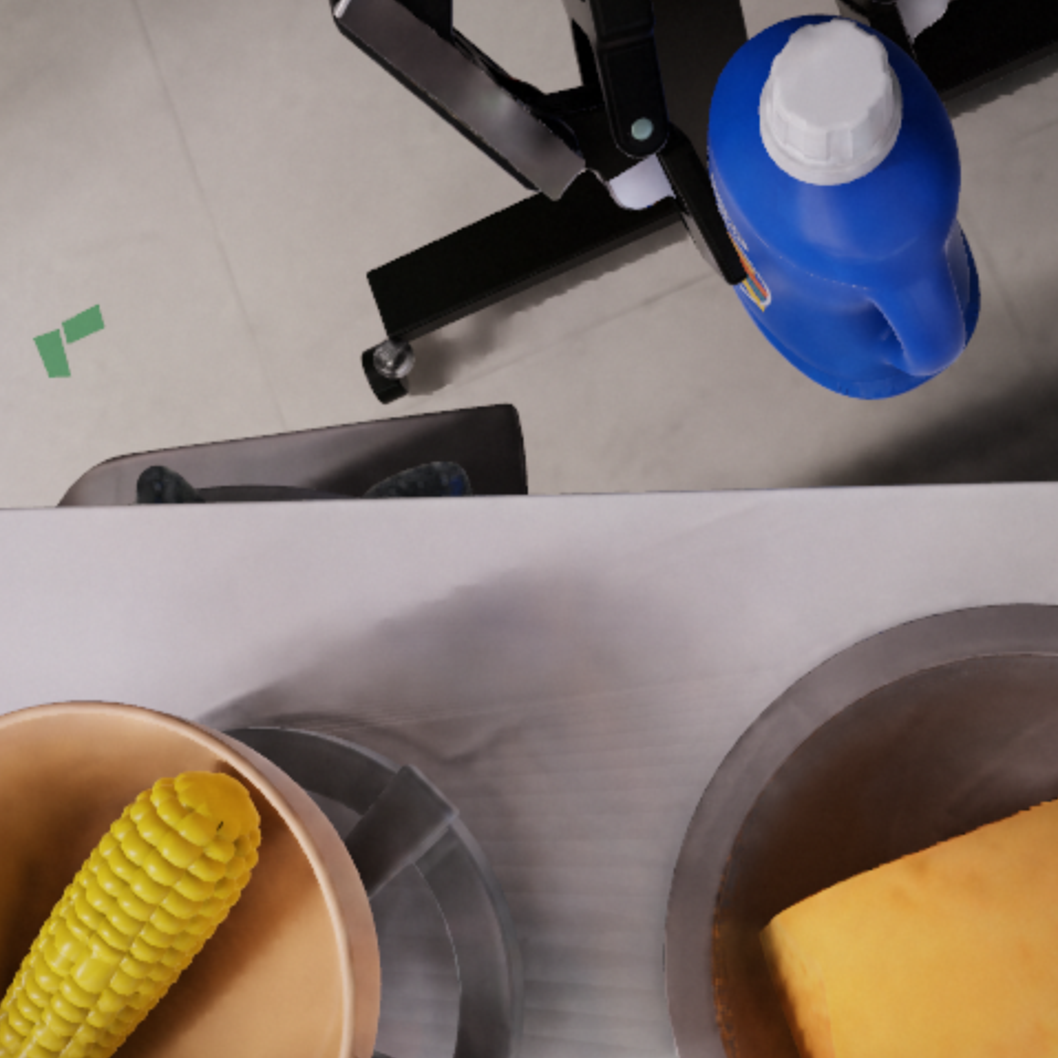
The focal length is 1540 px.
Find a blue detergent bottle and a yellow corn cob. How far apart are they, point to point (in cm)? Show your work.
Blue detergent bottle: at (873, 310), depth ≈ 32.3 cm
Yellow corn cob: at (76, 984), depth ≈ 32.5 cm
Gap across the image ≈ 22.0 cm
Depth gap = 32.5 − 32.3 = 0.2 cm
Straight-line distance = √(gap across the image² + depth gap²) = √(22.0² + 0.2²) = 22.0 cm
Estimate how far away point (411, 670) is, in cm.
38.5
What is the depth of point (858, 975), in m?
0.31
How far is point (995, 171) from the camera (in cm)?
125.1
